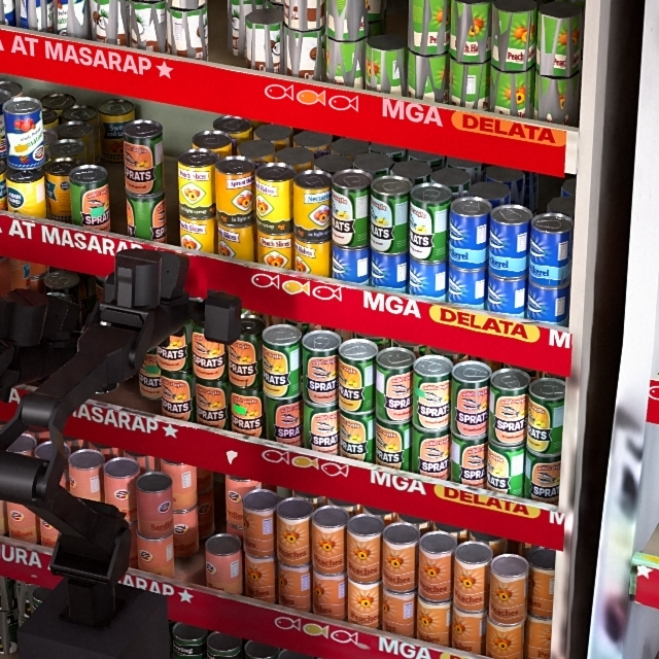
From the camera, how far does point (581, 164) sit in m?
3.095

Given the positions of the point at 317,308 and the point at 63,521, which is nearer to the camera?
the point at 63,521

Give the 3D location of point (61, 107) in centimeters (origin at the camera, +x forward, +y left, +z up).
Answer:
(368.7, 38.7, 32.0)

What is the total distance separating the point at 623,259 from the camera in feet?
10.923

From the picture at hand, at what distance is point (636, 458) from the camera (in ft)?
10.686

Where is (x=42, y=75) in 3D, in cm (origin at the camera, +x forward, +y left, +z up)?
(334.8, 37.6, 33.2)

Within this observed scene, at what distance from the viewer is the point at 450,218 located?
10.631 ft

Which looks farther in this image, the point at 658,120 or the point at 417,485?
the point at 417,485

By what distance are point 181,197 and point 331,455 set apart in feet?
1.347

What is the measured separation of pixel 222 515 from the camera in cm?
389.4

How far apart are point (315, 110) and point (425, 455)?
0.523 metres

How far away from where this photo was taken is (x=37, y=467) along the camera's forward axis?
291.3 centimetres

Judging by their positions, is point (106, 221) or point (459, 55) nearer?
point (459, 55)

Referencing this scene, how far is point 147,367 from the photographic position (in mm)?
3626

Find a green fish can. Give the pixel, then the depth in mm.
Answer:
[427, 222], 3241 mm

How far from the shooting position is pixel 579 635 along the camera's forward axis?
3526mm

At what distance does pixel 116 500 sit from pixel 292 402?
36.2 cm

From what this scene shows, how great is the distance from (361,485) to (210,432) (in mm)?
228
